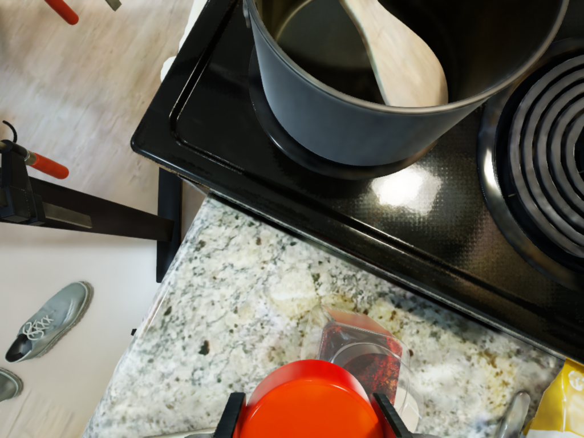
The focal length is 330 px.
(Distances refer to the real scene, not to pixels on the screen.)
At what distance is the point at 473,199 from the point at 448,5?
161mm

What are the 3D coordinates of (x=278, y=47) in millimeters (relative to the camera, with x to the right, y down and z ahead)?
(-7, -87, 167)

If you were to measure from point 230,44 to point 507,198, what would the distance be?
29.7 centimetres

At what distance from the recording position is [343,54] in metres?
0.28

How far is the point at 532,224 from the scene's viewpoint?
1.041 feet

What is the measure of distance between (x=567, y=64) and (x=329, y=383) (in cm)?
34.0

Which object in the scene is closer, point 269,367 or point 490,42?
point 490,42

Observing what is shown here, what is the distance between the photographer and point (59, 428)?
1.11 meters

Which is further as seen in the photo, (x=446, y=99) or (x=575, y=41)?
(x=575, y=41)

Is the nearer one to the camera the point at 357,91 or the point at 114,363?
the point at 357,91

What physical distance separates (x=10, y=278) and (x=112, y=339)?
1.403 feet

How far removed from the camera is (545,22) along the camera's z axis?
0.580ft

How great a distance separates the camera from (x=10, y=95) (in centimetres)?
124.8

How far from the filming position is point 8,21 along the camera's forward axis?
1283mm

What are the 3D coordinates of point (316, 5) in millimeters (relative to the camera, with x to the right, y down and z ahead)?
(22, -186, 289)

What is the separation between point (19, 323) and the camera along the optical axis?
3.776 ft

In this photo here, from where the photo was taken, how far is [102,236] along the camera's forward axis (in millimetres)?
1187
